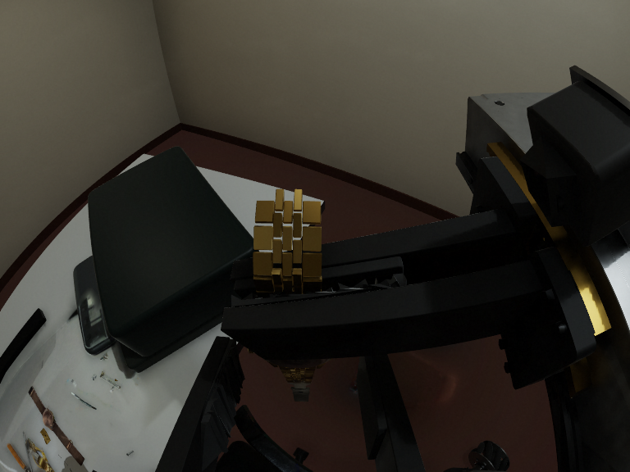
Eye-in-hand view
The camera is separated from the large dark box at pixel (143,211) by 17.8 inches.
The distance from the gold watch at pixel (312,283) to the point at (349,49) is 60.9 inches.
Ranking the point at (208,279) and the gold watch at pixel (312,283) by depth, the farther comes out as the point at (208,279).
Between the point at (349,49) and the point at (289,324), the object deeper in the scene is the point at (349,49).
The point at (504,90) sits 37.3 inches from the camera.
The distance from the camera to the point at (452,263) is 2.7 inches.
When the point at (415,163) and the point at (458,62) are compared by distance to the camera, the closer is the point at (458,62).
